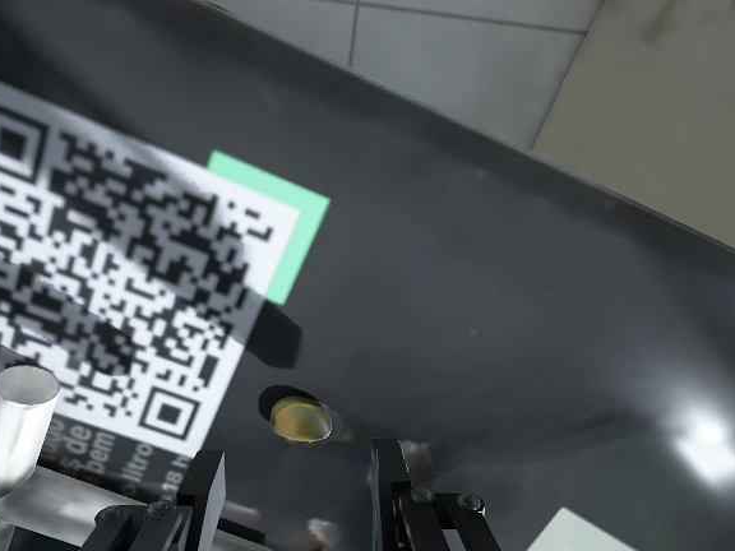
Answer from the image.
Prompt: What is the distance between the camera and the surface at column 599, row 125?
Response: ~62 cm.

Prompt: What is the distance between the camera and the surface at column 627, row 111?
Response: ~57 cm.

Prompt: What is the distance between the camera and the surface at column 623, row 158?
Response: ~55 cm.

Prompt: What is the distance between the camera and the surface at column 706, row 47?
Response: ~48 cm.

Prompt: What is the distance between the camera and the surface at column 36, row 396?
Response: ~16 cm.

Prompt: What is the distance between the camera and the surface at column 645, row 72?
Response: ~56 cm.

